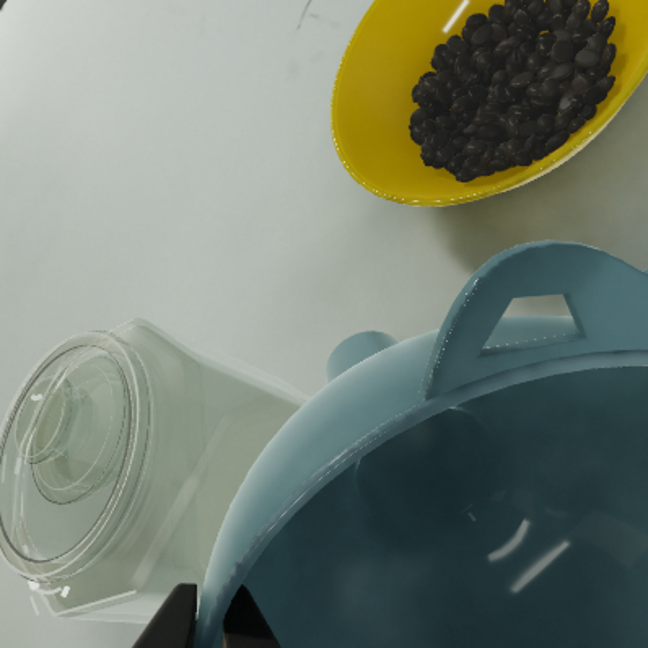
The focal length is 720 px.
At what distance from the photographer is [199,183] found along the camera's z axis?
0.485 m

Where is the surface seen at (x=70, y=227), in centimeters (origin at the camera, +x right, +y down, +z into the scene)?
(-20.9, -8.0, 57.5)

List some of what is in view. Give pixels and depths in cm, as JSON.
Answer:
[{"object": "black beans", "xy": [505, 93], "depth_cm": 33.4}]

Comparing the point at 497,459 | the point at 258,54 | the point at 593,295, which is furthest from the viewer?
the point at 258,54

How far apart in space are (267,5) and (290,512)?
49.1cm

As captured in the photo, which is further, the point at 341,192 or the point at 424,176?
the point at 341,192

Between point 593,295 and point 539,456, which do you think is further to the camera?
point 539,456

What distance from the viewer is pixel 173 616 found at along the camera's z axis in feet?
0.295

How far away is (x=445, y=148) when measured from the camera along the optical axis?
13.40 inches

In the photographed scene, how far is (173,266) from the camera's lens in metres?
0.471

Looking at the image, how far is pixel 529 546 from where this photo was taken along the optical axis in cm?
15.4

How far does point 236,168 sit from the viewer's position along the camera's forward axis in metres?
0.465

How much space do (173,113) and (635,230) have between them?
358 millimetres

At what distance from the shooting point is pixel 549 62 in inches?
13.02

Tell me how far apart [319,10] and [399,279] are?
0.709 ft

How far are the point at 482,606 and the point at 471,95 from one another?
25.5 centimetres

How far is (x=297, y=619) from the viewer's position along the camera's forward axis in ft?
0.454

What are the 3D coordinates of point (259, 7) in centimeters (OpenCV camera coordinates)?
(-4.6, -22.6, 51.2)
